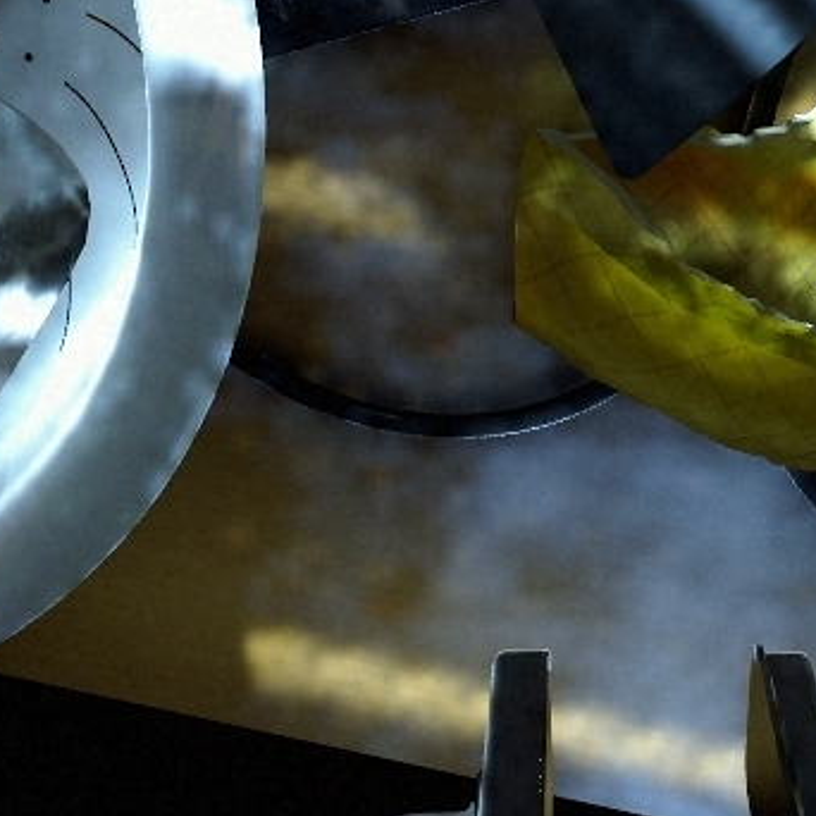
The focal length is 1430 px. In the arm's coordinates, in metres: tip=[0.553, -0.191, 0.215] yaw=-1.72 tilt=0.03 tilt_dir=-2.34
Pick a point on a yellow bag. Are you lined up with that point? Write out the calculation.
Yellow bag: pixel (721, 342)
Where the gripper would land: (593, 199)
Error right in the image: about 0.033 m
Error up in the image: about -0.037 m
Image right, in the arm's axes = (cos(yaw), sin(yaw)) = (cos(-1.72), sin(-1.72)) = (-0.149, -0.989)
Image up, in the arm's axes = (-sin(yaw), cos(yaw)) = (0.989, -0.149)
Move = error right * image right + error up * image up = 0.033 * (-0.149, -0.989) + (-0.037) * (0.989, -0.149) = (-0.042, -0.027) m
Goal = tip + move = (0.553, -0.191) + (-0.042, -0.027) = (0.511, -0.218) m
Distance to move = sqrt((-0.042)^2 + (-0.027)^2) = 0.050 m
Lined up (within 0.02 m)? 0.050 >= 0.02, so no
